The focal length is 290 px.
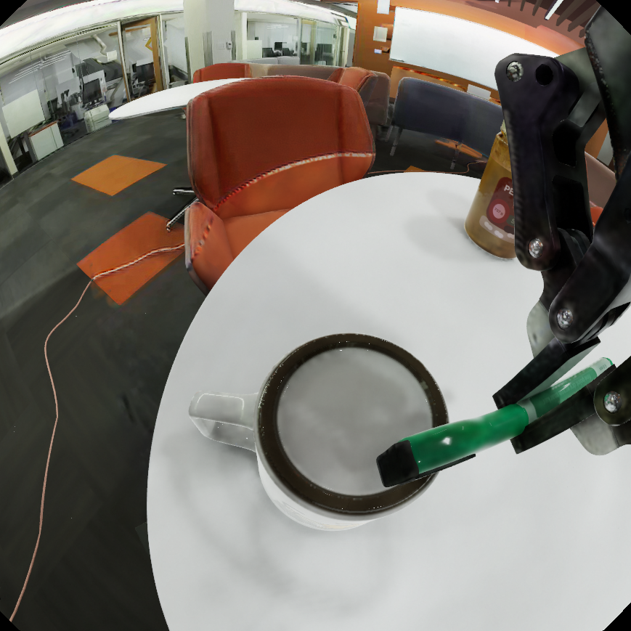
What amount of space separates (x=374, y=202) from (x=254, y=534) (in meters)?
0.375

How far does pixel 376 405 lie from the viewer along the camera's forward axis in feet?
0.346

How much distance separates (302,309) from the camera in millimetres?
245

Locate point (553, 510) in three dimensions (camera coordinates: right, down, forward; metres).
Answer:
(0.184, 0.149, 0.137)

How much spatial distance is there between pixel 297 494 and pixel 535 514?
0.648 feet

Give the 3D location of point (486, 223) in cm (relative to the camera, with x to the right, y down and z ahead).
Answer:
(20.0, -10.8, 29.2)

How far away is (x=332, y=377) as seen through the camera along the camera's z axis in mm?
112

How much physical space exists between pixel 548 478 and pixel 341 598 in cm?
17.6

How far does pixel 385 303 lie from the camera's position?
0.254m

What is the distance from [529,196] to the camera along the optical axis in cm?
5.6

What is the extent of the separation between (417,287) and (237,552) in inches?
10.20

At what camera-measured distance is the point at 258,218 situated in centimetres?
82.0

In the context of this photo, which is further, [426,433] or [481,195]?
[481,195]

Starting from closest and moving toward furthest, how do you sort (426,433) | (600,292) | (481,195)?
(600,292), (426,433), (481,195)

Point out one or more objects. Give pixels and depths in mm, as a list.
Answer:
- white mug (354, 404): 105 mm

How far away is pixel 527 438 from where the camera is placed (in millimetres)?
67

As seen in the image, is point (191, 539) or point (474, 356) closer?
point (191, 539)

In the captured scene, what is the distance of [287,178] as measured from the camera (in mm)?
840
